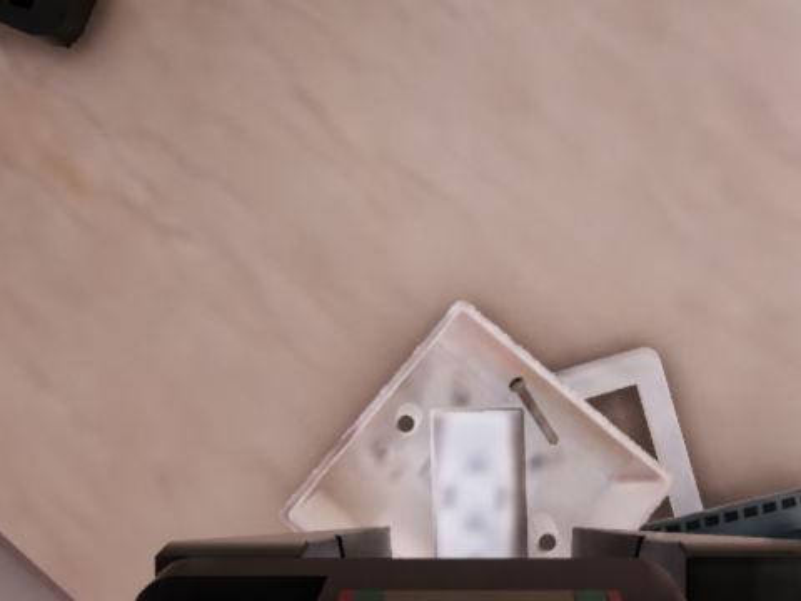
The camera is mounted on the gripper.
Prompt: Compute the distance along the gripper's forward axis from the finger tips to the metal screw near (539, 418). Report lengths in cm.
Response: 5.4 cm

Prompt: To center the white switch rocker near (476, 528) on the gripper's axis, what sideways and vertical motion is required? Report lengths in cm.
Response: left: 0.1 cm / down: 1.6 cm

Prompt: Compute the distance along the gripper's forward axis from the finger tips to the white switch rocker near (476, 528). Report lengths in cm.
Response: 5.4 cm

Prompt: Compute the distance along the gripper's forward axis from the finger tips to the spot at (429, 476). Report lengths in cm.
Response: 5.7 cm

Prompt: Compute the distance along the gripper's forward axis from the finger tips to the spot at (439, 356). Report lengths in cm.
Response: 5.9 cm

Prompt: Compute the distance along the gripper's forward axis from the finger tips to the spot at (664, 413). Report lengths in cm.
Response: 6.1 cm

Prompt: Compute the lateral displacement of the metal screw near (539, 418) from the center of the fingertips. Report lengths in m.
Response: right: 0.021 m

